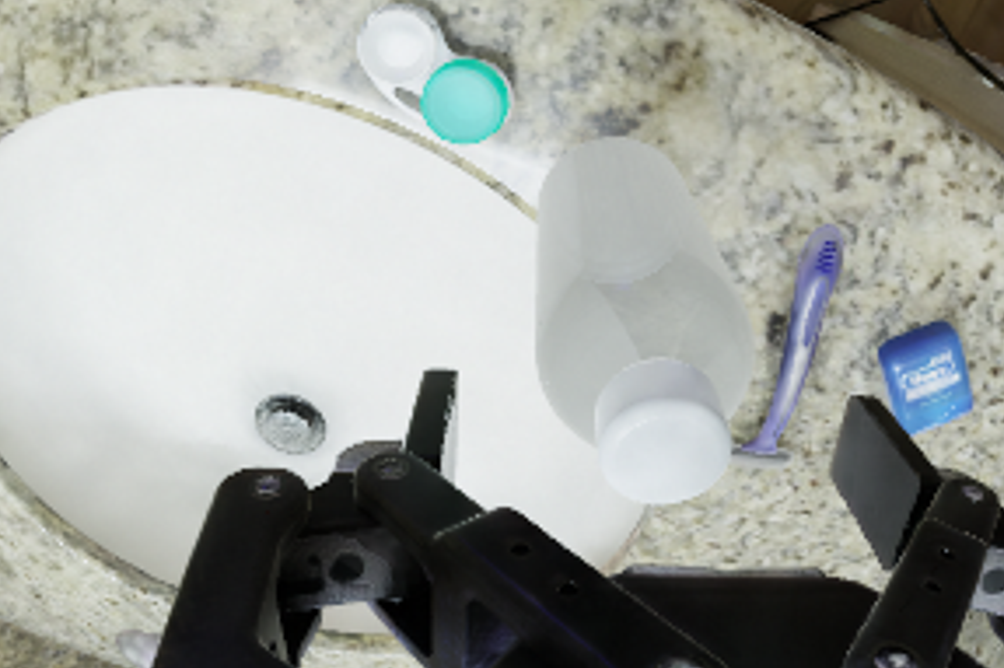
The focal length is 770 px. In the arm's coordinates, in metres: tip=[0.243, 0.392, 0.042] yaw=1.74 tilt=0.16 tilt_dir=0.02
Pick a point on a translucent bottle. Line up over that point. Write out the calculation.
Translucent bottle: at (627, 222)
Where the gripper would land: (614, 186)
Error right in the picture ≈ -0.004 m
Error up in the picture ≈ 0.021 m, after correcting for the viewing angle (in raw pixels, the point is below the landing spot)
Picture right, in the arm's axes = (cos(yaw), sin(yaw)) = (cos(1.74), sin(1.74)) = (-0.168, 0.986)
Picture up, in the arm's axes = (-sin(yaw), cos(yaw)) = (-0.986, -0.168)
Move = error right * picture right + error up * picture up = -0.004 * (-0.168, 0.986) + 0.021 * (-0.986, -0.168) = (-0.020, -0.007) m
Target = tip + move = (0.243, 0.392) + (-0.020, -0.007) = (0.223, 0.385) m
Length of the move = sqrt((-0.020)^2 + (-0.007)^2) = 0.021 m
Lined up before moving (within 0.02 m)? 0.021 >= 0.02, so no
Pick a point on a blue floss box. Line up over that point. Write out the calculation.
Blue floss box: at (911, 382)
Where the gripper would land: (614, 186)
Error right in the picture ≈ 0.143 m
Error up in the picture ≈ -0.069 m
Picture right, in the arm's axes = (cos(yaw), sin(yaw)) = (cos(1.74), sin(1.74)) = (-0.168, 0.986)
Picture up, in the arm's axes = (-sin(yaw), cos(yaw)) = (-0.986, -0.168)
Move = error right * picture right + error up * picture up = 0.143 * (-0.168, 0.986) + (-0.069) * (-0.986, -0.168) = (0.044, 0.153) m
Target = tip + move = (0.243, 0.392) + (0.044, 0.153) = (0.287, 0.545) m
Length of the move = sqrt(0.044^2 + 0.153^2) = 0.159 m
Lined up before moving (within 0.02 m)? 0.159 >= 0.02, so no
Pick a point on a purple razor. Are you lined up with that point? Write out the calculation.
Purple razor: at (792, 375)
Where the gripper would land: (614, 186)
Error right in the picture ≈ 0.084 m
Error up in the picture ≈ -0.069 m
Picture right, in the arm's axes = (cos(yaw), sin(yaw)) = (cos(1.74), sin(1.74)) = (-0.168, 0.986)
Picture up, in the arm's axes = (-sin(yaw), cos(yaw)) = (-0.986, -0.168)
Move = error right * picture right + error up * picture up = 0.084 * (-0.168, 0.986) + (-0.069) * (-0.986, -0.168) = (0.054, 0.094) m
Target = tip + move = (0.243, 0.392) + (0.054, 0.094) = (0.297, 0.486) m
Length of the move = sqrt(0.054^2 + 0.094^2) = 0.108 m
Lined up (within 0.02 m)? 0.108 >= 0.02, so no
